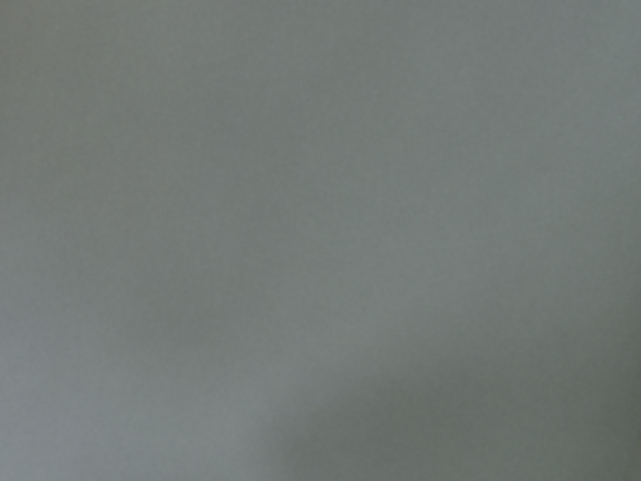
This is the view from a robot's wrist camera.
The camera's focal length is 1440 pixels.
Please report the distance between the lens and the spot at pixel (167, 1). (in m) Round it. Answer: 0.12m
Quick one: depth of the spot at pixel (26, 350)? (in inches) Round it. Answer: 5in
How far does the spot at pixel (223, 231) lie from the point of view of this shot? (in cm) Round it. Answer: 13cm
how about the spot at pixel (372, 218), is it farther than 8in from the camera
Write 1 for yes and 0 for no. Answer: 0
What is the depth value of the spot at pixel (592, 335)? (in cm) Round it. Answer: 13cm
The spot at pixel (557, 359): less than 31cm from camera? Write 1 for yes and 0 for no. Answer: 1
